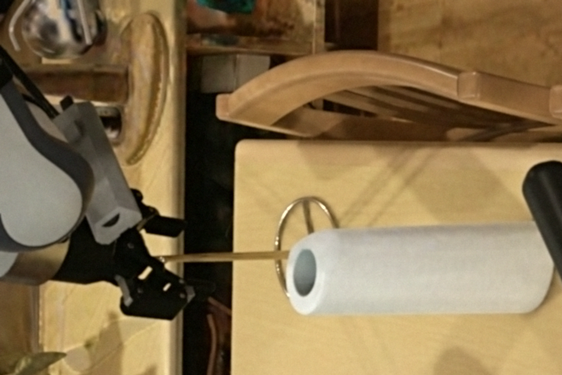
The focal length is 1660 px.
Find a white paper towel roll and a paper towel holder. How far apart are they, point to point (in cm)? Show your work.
White paper towel roll: at (468, 269), depth ≈ 157.0 cm
Paper towel holder: at (267, 254), depth ≈ 190.5 cm
Difference in the image plane ≈ 21.3 cm
Depth difference = 190.5 - 157.0 = 33.5 cm
Total distance = sqrt(difference in the image plane^2 + depth difference^2) = sqrt(21.3^2 + 33.5^2) = 39.7 cm
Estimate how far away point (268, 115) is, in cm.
192.3
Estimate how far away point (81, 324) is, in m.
3.14
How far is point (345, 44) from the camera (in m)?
3.04
